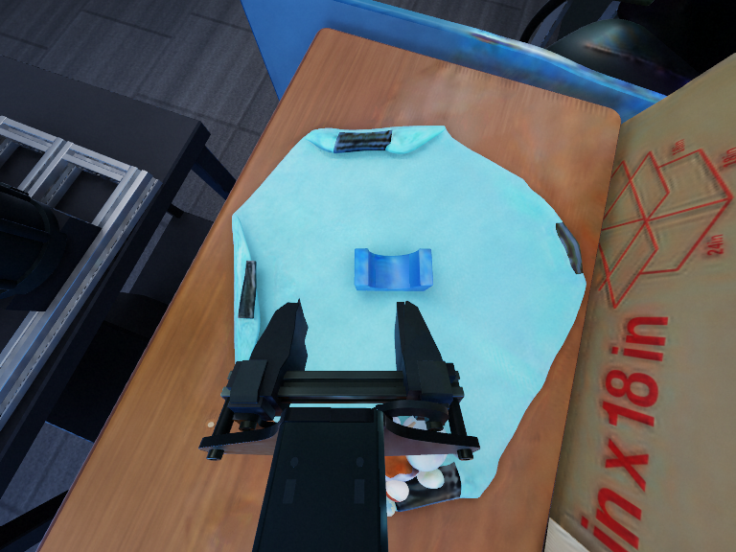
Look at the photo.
Measured from the camera, point (693, 73) is 580 millimetres away.
The distance from the camera to the blue block @ (376, 268) is 202 millimetres.
The estimated distance from point (693, 73) to the blue block @ (376, 268) is 968 millimetres.
